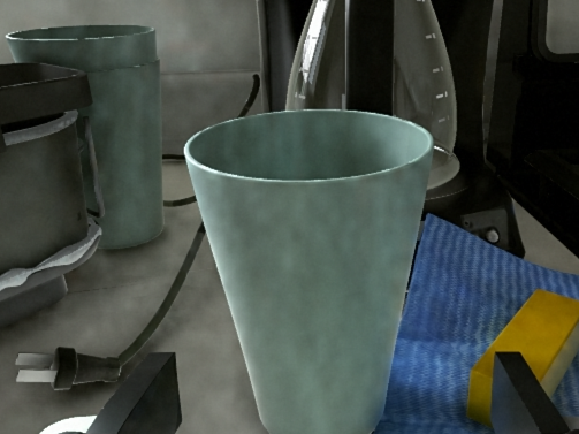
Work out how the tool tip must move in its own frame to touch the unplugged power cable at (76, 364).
left 122 mm, down 45 mm, forward 80 mm

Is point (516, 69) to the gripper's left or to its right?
right

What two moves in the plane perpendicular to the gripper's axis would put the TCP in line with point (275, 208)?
left 18 mm, up 43 mm

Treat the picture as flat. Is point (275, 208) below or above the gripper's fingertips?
above

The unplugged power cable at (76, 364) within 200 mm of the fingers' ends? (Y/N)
Y

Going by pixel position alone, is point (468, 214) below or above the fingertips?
above

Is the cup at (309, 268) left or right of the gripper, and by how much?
left 9 mm

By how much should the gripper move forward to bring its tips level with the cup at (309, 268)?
18 mm

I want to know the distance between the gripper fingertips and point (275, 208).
48 mm

